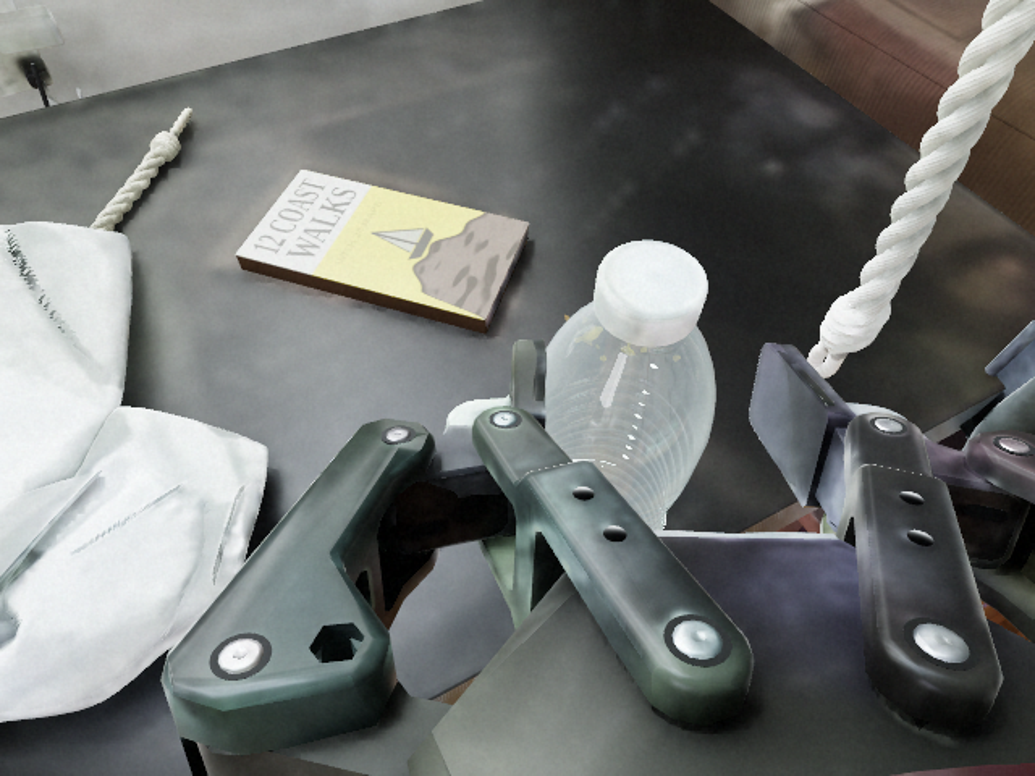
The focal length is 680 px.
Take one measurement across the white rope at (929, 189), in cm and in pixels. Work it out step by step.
Actual span ≈ 1.3 cm
Endpoints: (905, 177), (947, 198)
Span in the image = sqrt((947 - 905)^2 + (198 - 177)^2) = 47 px
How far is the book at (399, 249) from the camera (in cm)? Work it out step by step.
Actual span ≈ 17.6 cm
Endpoints: (267, 214), (511, 279)
Span in the image = sqrt((511 - 267)^2 + (279 - 214)^2) = 253 px
Depth = focal length * actual span / span in the image = 680 * 17.6 / 253 = 47.3 cm
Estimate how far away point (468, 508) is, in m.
0.12
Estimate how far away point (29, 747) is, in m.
0.29
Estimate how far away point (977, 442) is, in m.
0.12
